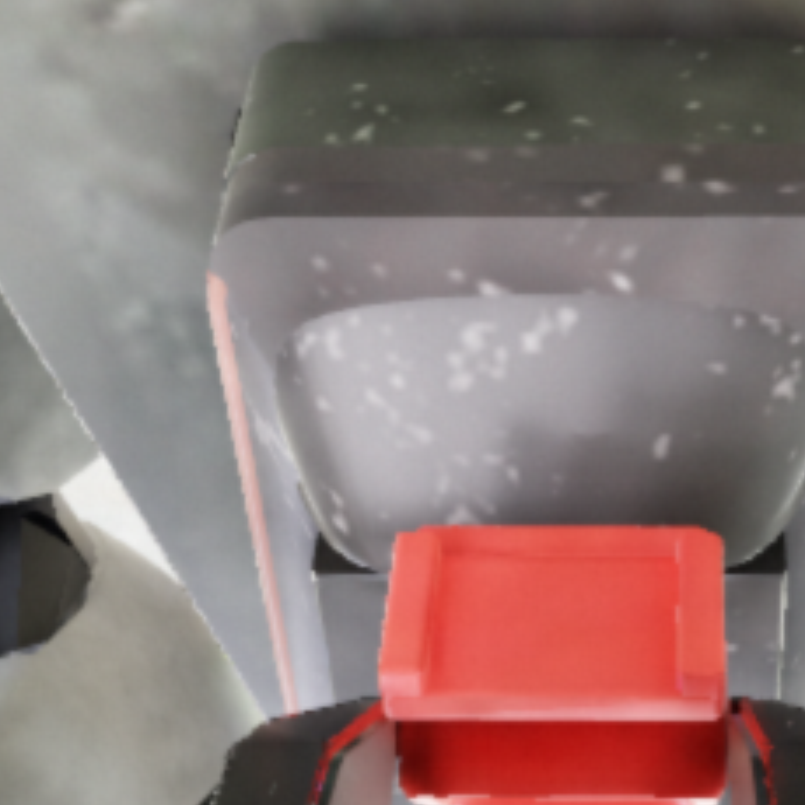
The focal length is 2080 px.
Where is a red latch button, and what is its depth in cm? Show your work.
Location: (621, 680)
Edge pixels: (378, 666), (723, 666)
Size in the image = 723 − 378 = 345 px
Actual size ≈ 2.7 cm
Depth = focal length × actual size ÷ size in the image = 2080 × 2.7 ÷ 345 = 16.3 cm
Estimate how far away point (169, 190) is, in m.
0.249
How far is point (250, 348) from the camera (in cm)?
21.3
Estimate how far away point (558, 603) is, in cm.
17.4
